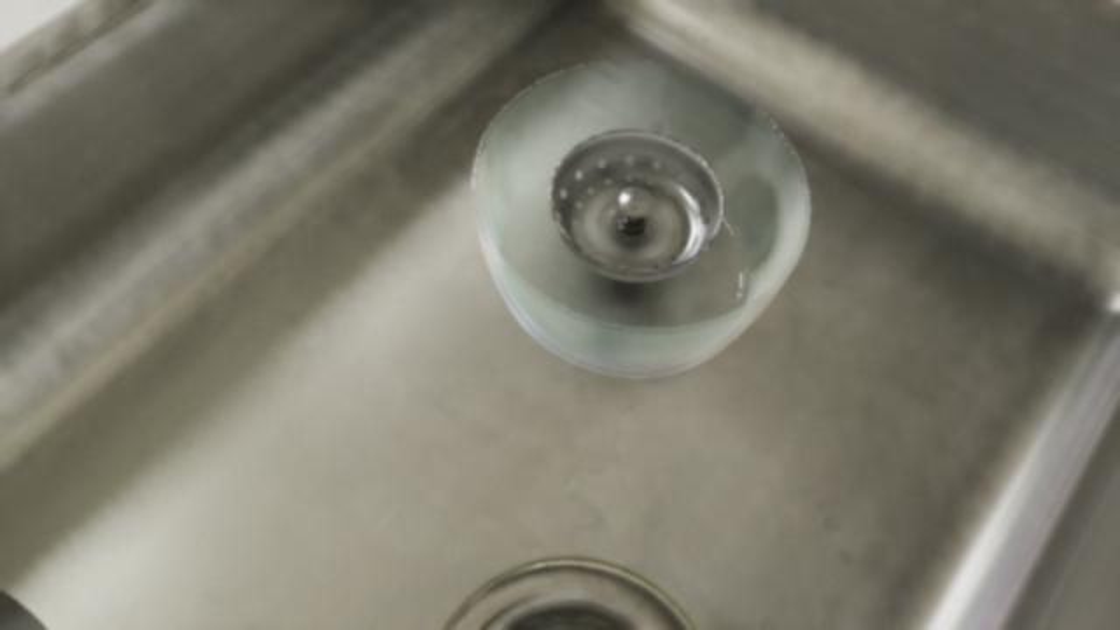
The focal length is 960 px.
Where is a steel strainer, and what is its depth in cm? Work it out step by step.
Pixel: (606, 217)
Opposite edges: (549, 205), (724, 205)
Size in the image = 724 - 549 = 175 px
Real size ≈ 8.1 cm
Distance from the camera = focal length × real size / size in the image = 960 × 8.1 / 175 = 44.4 cm
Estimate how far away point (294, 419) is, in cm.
42.9
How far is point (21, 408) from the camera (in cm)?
41.6
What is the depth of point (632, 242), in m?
0.449
